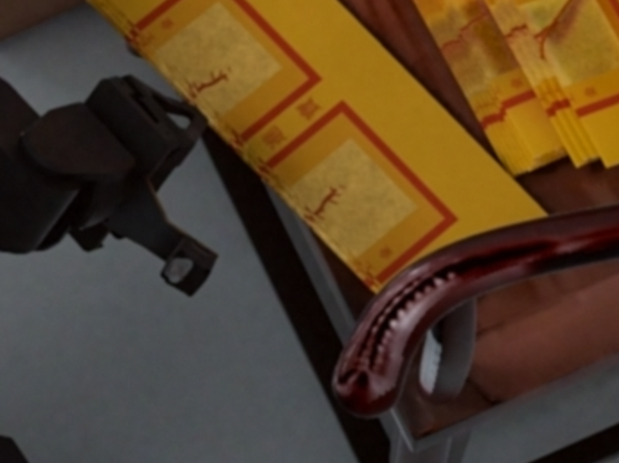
1. How much distance lies between the yellow sheets at <616, 112> and the yellow sheet at <218, 19>, point to point?
approximately 0.9 feet
2. What's the depth to the yellow sheets at <616, 112>?
approximately 6.9 feet
3. Range to the yellow sheet at <218, 19>?
approximately 7.0 feet
4. The surface at <410, 231> — depth?
approximately 6.8 feet
5. Give an estimate of the distance between the surface at <368, 49> and the surface at <410, 231>.
approximately 0.5 feet
6. Please compute the straight-line distance between the surface at <162, 255> and the surface at <528, 172>.
approximately 1.0 feet
